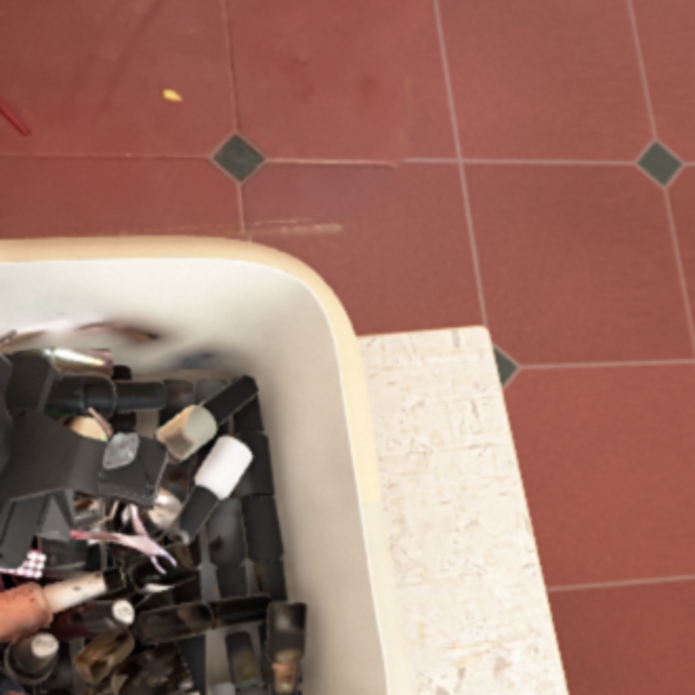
(1) How far from the camera would you say the orange nail polish bottle at (28, 603) is? Report lengths in millimeters.
Solution: 835
(2) Figure out whether the surface at (24, 414) or the dark nail polish bottle at (190, 624) is nearer the camera.
Solution: surface at (24, 414)
(3) Give the depth of the surface at (160, 624) relative to the camera. Report lengths in millimeters.
Solution: 844
(4) is the surface at (129, 276) closer than 2000 mm to the camera
Yes or no?
Solution: yes
(5) What is the true 3D distance from the surface at (166, 595) to the orange nail polish bottle at (28, 603)? Report lengths in millimeters.
Solution: 95
(6) What's the depth of the surface at (326, 446) in this frame? Report lengths in millimeters.
Solution: 854
(7) i need the depth for the surface at (345, 580)
Report lengths in millimeters.
Solution: 827
(8) Can you tell if the surface at (118, 677) is more than 600 mm away from the camera? Yes or no?
Solution: yes
